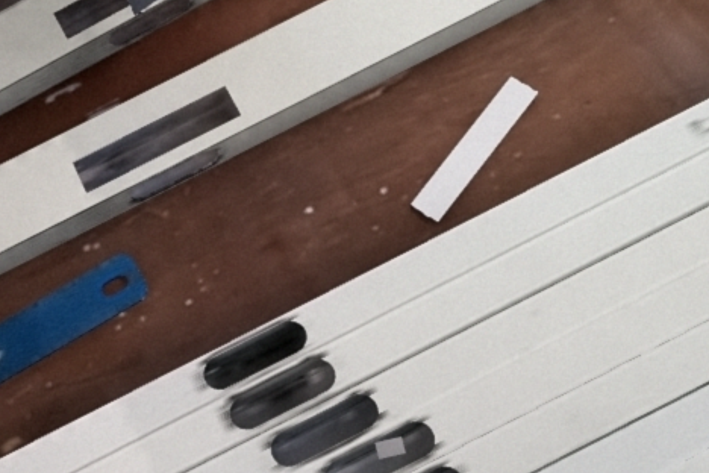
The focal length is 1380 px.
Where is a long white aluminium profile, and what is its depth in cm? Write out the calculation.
Position in the image: (602, 229)
Edge pixels: (214, 401), (237, 447)
Apparent span = √((237 − 214)² + (447 − 401)²) = 51 px
Physical span ≈ 2.0 cm
Depth = focal length × physical span ÷ apparent span = 1380 × 2.0 ÷ 51 = 54.1 cm
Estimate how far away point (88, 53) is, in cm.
65.5
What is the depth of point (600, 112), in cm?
59.6
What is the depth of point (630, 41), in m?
0.61
